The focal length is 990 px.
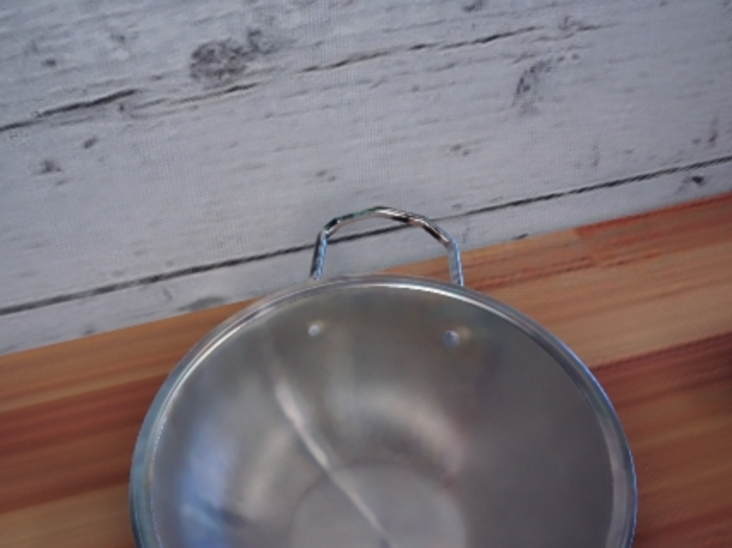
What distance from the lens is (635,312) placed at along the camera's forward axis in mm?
258

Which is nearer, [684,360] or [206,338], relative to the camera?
[206,338]

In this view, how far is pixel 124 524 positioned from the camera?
0.704ft

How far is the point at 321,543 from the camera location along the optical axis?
0.691 ft

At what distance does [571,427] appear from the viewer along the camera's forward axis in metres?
0.207

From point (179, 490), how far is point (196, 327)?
2.43 inches

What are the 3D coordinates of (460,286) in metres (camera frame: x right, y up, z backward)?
(0.021, -0.003, -0.221)

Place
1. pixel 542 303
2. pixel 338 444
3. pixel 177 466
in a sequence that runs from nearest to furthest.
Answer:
pixel 177 466
pixel 338 444
pixel 542 303

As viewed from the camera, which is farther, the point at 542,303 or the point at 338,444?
the point at 542,303

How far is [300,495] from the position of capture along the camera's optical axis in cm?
21.9

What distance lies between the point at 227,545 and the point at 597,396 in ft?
0.269

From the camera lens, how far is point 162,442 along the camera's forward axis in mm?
197

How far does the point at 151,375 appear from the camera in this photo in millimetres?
244

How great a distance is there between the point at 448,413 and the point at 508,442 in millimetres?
16

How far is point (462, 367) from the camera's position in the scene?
22.6 cm

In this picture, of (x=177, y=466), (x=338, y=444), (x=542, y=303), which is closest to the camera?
(x=177, y=466)

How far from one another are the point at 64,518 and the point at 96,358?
45 mm

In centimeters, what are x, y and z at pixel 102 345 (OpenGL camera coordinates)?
(-6.7, -1.8, -25.1)

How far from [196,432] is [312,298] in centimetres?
3.9

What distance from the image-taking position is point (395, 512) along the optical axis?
0.216 m

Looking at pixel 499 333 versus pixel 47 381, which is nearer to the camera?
pixel 499 333

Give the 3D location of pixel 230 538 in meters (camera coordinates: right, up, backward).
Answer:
(-0.028, -0.055, -0.207)
